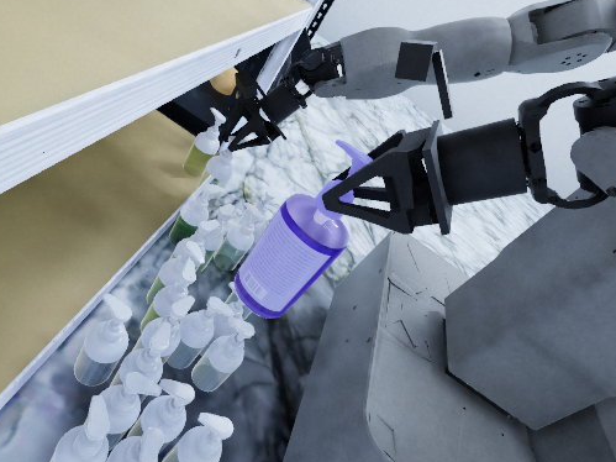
Operator: What's the range from the camera to pixel (464, 169)?
a) 1.900 m
b) 0.569 m
c) 0.311 m
d) 1.039 m
Robot: c) 0.311 m
Operator: camera distance: pixel (84, 167) less than pixel (69, 246)?
a) Yes
b) No
Robot: b) No
Operator: Is pixel (215, 169) nearer the camera than pixel (119, 40) is?
a) No
b) Yes
Robot: a) No
Operator: How far back from the lens is pixel (26, 24)?
a) 0.253 m
b) 0.140 m
Robot: a) 0.253 m
Operator: 1 m — is pixel (64, 206) closer than that to the camera?
a) Yes
b) No
Robot: a) Yes
Operator: What is the true 3D distance from pixel (84, 167) to pixel (69, 246)?
a) 0.128 m
b) 0.202 m
Robot: b) 0.202 m
